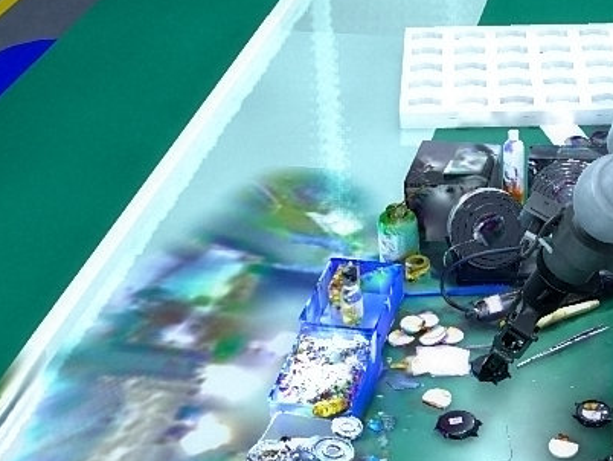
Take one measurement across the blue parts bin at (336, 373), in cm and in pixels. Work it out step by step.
Physical size ≈ 11.9 cm
Endpoints: (280, 371), (377, 376)
Size in the image = √((377 − 280)² + (376 − 371)²) = 97 px
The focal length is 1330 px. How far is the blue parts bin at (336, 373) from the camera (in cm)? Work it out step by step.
Depth = focal length × physical size ÷ size in the image = 1330 × 11.9 ÷ 97 = 163.2 cm
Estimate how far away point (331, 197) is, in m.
2.02
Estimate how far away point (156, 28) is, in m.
2.57
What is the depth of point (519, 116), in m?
2.20
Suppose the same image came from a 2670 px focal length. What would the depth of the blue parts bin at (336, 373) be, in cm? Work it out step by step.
Depth = focal length × physical size ÷ size in the image = 2670 × 11.9 ÷ 97 = 327.6 cm
